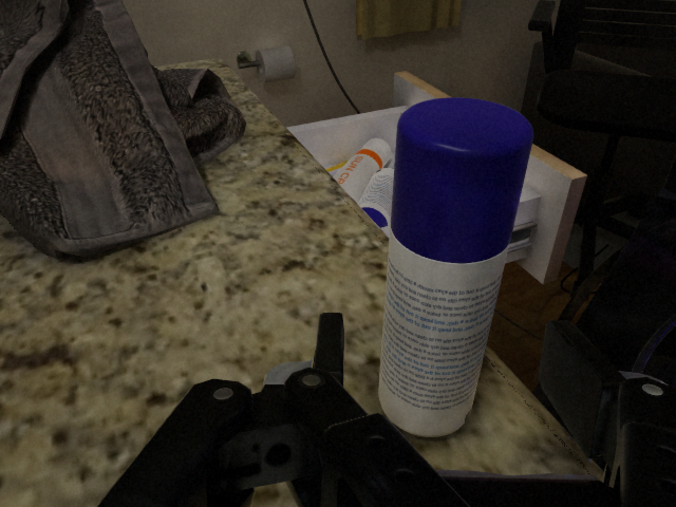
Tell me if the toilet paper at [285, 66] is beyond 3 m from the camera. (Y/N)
N
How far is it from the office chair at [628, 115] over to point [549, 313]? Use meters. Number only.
0.54
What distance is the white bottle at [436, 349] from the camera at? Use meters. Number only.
0.17
